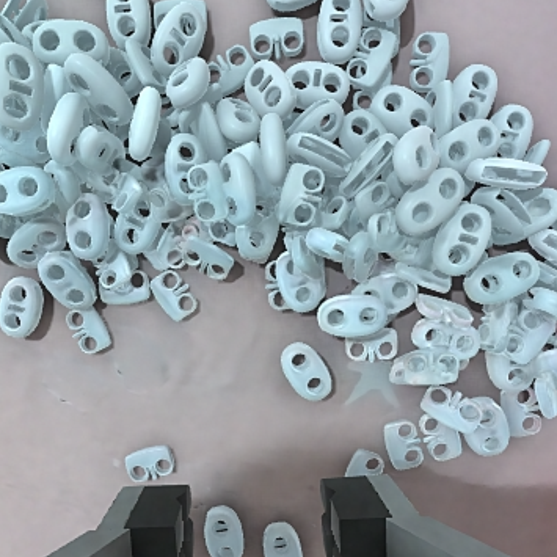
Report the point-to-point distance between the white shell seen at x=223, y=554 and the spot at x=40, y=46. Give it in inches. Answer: 7.1
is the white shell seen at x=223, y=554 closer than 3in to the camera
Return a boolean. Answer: false
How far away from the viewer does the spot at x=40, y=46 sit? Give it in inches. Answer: 4.2
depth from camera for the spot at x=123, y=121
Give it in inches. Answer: 4.6
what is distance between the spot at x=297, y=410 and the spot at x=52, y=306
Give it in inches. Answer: 3.9
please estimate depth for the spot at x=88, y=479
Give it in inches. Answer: 5.0
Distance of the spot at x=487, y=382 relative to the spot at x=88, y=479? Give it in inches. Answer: 6.1
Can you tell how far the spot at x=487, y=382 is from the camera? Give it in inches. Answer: 5.4
